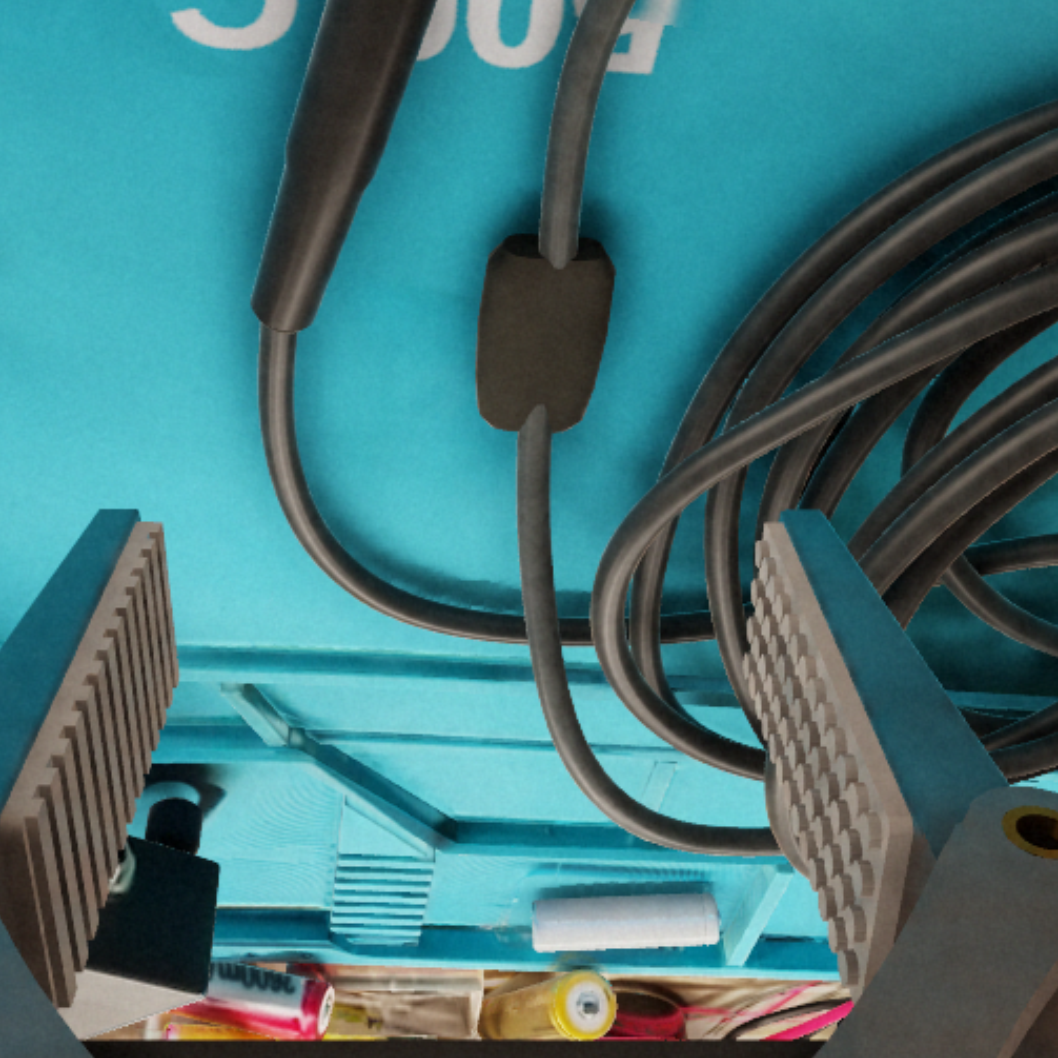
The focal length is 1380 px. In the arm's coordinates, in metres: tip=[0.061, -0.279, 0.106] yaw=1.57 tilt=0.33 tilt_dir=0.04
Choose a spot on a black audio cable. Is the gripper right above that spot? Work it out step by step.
Black audio cable: at (960, 331)
Going straight down, the gripper lands at: (455, 233)
Error right in the picture: about 0.073 m
Error up in the picture: about 0.001 m
Picture right, in the arm's axes = (cos(yaw), sin(yaw)) = (cos(1.57), sin(1.57)) = (0.001, 1.000)
Picture up, in the arm's axes = (-sin(yaw), cos(yaw)) = (-1.000, 0.001)
Move = error right * picture right + error up * picture up = 0.073 * (0.001, 1.000) + 0.001 * (-1.000, 0.001) = (-0.001, 0.073) m
New position = tip + move = (0.061, -0.279) + (-0.001, 0.073) = (0.060, -0.206) m
Distance to move = sqrt((-0.001)^2 + 0.073^2) = 0.073 m
Lined up (within 0.02 m)? 0.073 >= 0.02, so no
